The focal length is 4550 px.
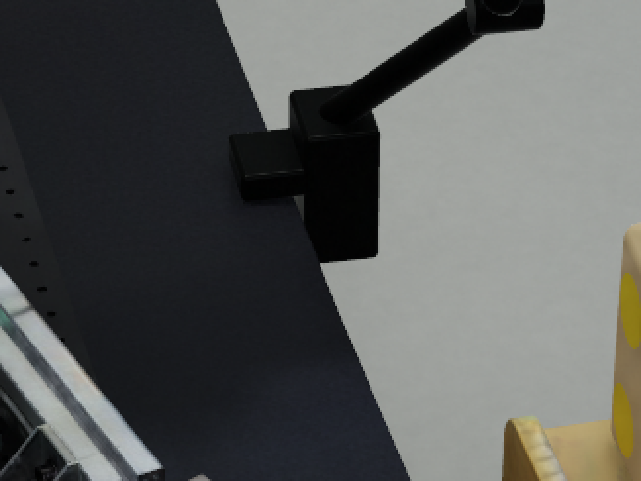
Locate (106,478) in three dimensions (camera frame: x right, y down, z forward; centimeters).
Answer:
(-11.5, 12.7, 244.9)

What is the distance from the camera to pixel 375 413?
258.0cm

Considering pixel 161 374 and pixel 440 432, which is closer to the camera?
pixel 161 374

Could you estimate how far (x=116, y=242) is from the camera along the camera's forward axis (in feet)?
8.902

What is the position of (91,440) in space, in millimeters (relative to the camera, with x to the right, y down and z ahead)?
(-125, 109, 2475)

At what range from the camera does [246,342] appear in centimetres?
263.4

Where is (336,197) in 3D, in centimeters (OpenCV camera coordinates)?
(0.9, -2.6, 275.2)

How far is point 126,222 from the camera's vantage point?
2.730m

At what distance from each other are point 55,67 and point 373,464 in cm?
44.4

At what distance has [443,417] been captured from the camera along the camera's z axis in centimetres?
372.7

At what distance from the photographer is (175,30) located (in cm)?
290.1

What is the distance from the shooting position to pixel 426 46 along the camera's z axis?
2.636 meters

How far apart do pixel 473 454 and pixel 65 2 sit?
2.875ft

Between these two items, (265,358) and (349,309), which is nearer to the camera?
(265,358)

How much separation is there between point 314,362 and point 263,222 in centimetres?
14.1

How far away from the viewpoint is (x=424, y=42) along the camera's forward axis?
8.653ft

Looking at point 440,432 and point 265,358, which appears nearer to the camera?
point 265,358

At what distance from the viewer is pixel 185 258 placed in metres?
2.701

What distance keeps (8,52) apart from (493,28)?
1.405ft

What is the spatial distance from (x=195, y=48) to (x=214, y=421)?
1.259 ft

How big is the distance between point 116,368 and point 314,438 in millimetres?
131
